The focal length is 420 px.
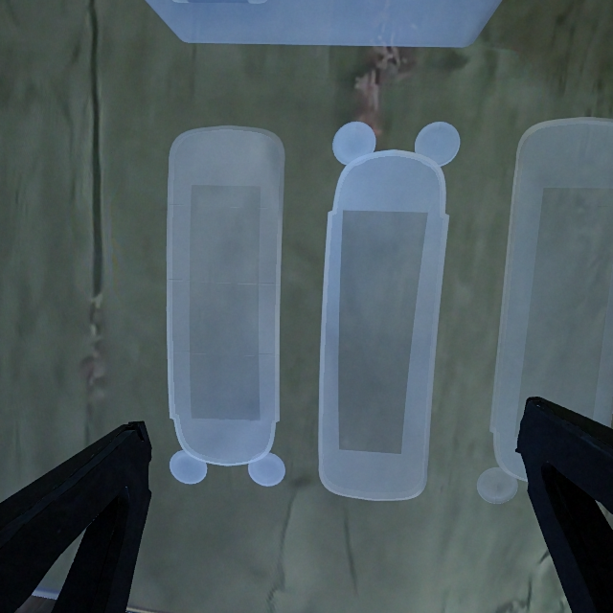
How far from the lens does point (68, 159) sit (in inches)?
9.60

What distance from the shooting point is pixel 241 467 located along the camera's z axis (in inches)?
10.32

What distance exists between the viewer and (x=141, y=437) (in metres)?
0.10

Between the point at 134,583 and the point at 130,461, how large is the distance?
0.858 ft

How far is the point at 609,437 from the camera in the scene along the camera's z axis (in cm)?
7.1

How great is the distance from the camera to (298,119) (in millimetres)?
227

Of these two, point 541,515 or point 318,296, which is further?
point 318,296

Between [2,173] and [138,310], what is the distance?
0.12m

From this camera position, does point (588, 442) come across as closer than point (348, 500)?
Yes

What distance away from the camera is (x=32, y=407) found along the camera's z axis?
27.1cm

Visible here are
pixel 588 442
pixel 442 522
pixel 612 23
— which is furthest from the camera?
pixel 442 522

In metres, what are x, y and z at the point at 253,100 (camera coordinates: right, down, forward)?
(-0.029, -0.113, 0.228)

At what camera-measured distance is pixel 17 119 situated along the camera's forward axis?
243 millimetres

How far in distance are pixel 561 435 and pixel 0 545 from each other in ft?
0.29

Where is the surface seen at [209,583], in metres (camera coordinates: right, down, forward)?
(-0.065, 0.185, 0.277)

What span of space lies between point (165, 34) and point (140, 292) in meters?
0.14

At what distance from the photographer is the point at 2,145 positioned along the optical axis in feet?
0.81

